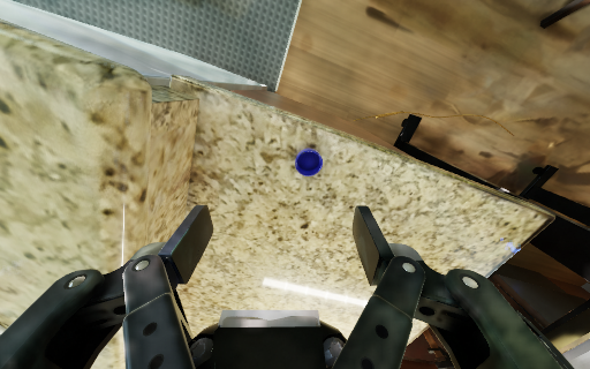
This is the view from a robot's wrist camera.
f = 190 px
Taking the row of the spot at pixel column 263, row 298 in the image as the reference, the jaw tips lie above it.
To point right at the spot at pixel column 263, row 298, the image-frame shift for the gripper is down.
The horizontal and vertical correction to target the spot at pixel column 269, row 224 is 1.1 inches left and 3.9 inches down.
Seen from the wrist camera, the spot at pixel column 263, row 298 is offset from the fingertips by 1.9 inches left.
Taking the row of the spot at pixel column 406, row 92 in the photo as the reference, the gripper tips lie below it.
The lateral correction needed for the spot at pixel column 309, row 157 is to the right.
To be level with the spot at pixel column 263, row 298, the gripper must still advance 3.5 inches.
